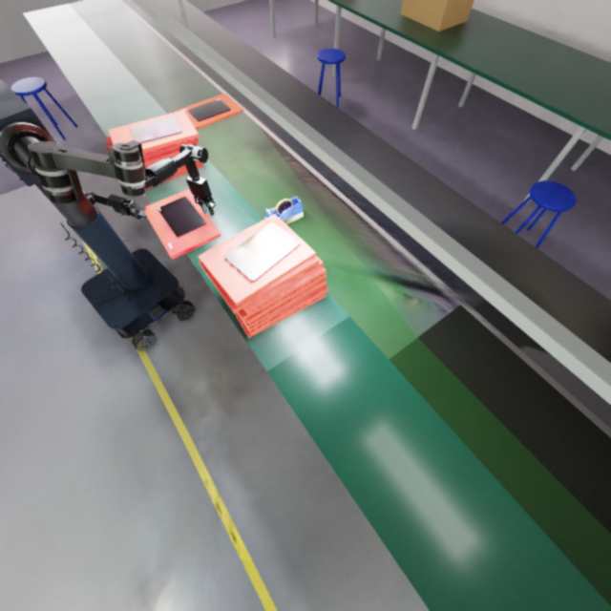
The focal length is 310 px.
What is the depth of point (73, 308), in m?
2.260
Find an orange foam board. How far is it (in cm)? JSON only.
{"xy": [169, 243], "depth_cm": 156.2}
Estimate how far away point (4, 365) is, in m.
2.046
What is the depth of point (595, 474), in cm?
107.4
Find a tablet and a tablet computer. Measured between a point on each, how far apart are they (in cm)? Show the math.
Tablet: pixel (145, 133), depth ≈ 170.6 cm
Tablet computer: pixel (177, 209), depth ≈ 166.9 cm
Difference in the image plane ≈ 47.0 cm
Depth difference = 170.6 - 166.9 = 3.7 cm
Straight-line distance = √(difference in the image plane² + depth difference²) = √(47.0² + 3.7²) = 47.1 cm
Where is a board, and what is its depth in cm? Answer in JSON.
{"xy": [256, 322], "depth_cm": 123.5}
